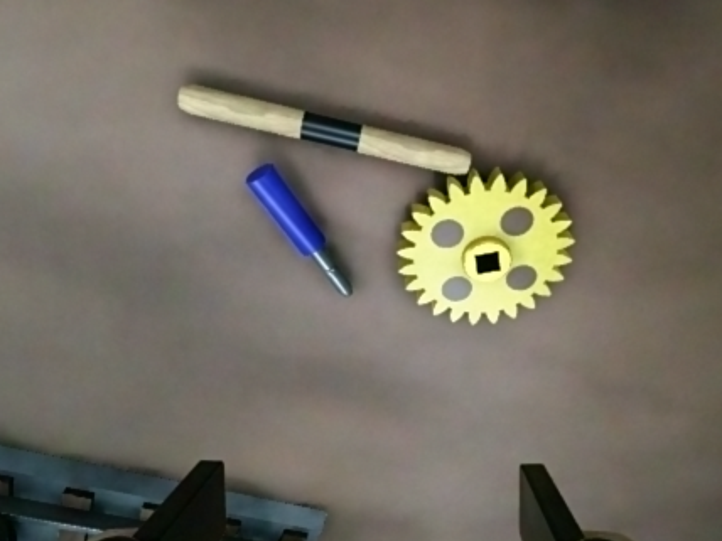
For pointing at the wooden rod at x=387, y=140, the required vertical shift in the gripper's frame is up.
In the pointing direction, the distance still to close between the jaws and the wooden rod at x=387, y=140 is 3 cm.
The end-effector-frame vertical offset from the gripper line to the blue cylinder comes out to 9 cm up.
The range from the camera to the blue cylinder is 19 cm.
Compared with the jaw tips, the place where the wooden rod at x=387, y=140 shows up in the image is higher.
